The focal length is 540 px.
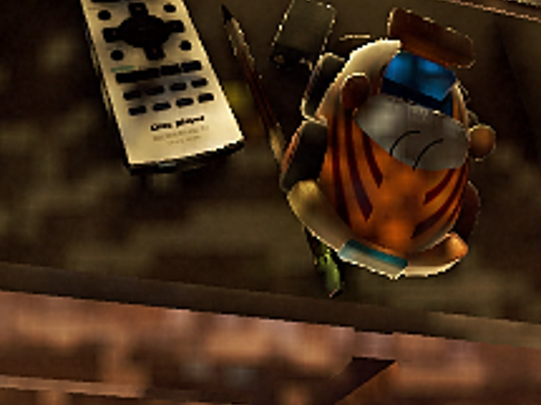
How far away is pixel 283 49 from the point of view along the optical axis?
10.79 inches

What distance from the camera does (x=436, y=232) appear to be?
207 millimetres

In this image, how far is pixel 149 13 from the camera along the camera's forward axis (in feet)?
0.874

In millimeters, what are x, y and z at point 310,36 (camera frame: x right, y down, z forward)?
(23, -91, 278)

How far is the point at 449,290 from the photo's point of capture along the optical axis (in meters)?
0.241

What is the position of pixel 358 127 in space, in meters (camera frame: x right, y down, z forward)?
(0.036, -0.032, 0.209)

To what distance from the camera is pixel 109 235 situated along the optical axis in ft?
0.739

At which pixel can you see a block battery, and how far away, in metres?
[308,23], 0.283 metres

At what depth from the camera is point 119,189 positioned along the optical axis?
0.235m

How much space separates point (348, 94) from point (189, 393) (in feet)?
0.457

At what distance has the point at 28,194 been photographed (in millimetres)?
227

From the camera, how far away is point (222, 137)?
0.237m
